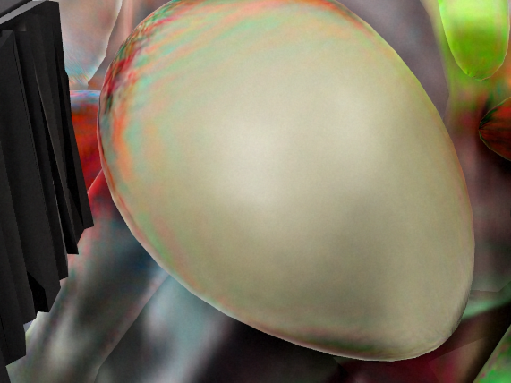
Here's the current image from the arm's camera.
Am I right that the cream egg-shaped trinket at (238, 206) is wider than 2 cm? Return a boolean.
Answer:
true
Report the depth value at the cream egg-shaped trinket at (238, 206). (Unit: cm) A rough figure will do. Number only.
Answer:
8
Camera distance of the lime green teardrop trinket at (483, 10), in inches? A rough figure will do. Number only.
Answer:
4
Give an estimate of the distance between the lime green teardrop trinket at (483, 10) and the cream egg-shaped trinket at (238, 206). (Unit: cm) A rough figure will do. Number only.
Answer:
5
